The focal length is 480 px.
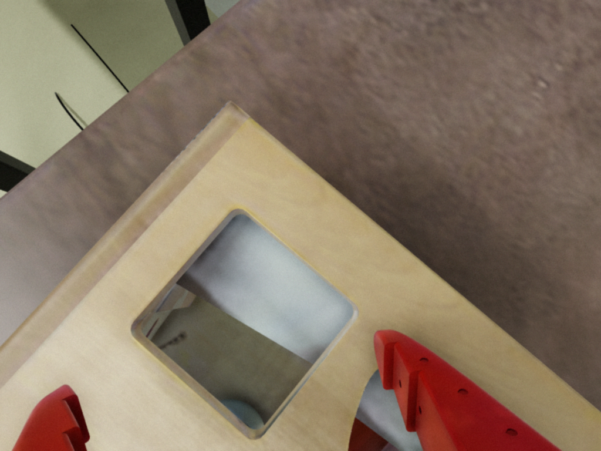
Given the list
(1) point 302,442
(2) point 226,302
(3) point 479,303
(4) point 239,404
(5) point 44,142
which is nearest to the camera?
(1) point 302,442

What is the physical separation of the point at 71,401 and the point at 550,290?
25.4 centimetres

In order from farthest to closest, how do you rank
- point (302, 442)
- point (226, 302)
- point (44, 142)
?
1. point (44, 142)
2. point (226, 302)
3. point (302, 442)

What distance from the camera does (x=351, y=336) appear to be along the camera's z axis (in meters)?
0.120

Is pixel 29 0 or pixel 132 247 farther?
pixel 29 0

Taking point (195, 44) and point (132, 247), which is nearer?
point (132, 247)

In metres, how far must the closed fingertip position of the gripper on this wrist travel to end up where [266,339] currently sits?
0.147

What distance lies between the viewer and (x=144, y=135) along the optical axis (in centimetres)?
26.8

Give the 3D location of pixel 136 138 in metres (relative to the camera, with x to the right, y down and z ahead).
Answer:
(-0.091, -0.048, 0.267)

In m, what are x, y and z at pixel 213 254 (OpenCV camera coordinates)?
(-0.026, 0.009, 0.143)

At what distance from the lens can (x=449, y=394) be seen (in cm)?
7.8

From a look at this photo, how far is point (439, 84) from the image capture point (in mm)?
280

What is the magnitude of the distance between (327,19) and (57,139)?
898mm

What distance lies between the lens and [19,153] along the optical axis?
1001 millimetres

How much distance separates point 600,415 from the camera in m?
0.121

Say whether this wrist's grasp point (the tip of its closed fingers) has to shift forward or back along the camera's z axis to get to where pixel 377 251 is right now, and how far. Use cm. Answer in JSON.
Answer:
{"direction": "forward", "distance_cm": 1.8}

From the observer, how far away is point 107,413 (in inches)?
4.54

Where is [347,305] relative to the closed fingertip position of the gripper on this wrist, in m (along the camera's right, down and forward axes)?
(0.014, -0.004, 0.028)

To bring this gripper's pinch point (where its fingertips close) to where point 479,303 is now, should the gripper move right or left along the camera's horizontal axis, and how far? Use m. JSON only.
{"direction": "right", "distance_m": 0.099}

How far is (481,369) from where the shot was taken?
0.121m

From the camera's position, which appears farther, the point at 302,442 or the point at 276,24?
the point at 276,24

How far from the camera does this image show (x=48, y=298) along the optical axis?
119mm

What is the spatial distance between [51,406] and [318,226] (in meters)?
0.070

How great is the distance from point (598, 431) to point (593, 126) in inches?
8.54

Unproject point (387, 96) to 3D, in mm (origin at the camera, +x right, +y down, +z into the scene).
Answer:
(50, -74, 277)

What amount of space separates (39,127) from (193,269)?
1029 mm
